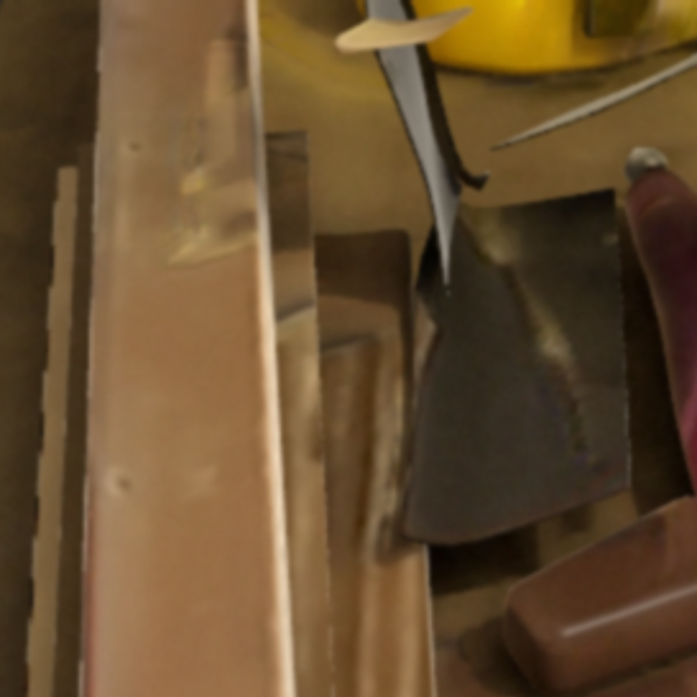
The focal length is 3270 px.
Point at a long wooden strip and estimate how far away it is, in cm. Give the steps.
Position in the image: (164, 550)
Edge pixels: (86, 408), (278, 408)
Apparent size = 278 - 86 = 192 px
True size ≈ 3.7 cm
Depth = focal length × true size / apparent size = 3270 × 3.7 / 192 = 63.0 cm
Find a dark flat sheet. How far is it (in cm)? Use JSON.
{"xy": [504, 458], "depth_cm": 69.3}
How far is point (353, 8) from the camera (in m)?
0.909
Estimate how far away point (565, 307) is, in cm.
73.4
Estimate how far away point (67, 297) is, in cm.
74.2
